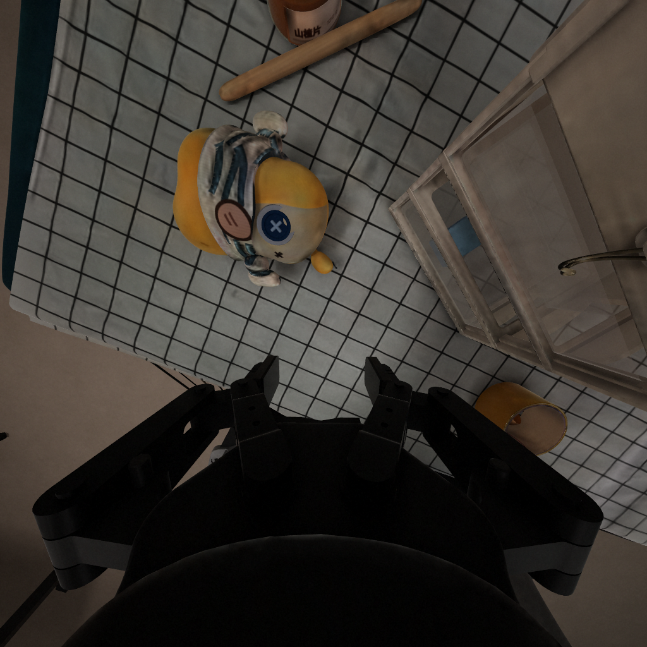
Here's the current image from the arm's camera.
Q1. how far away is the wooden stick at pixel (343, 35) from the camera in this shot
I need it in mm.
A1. Roughly 227 mm

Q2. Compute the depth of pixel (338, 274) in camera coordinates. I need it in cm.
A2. Roughly 29.8 cm

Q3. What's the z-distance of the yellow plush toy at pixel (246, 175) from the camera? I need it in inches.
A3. Roughly 7.1 in

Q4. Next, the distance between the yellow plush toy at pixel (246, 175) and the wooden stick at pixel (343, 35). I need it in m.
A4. Roughly 0.208 m

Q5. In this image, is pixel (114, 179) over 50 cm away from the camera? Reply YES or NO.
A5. NO

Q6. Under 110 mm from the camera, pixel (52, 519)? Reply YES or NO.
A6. YES

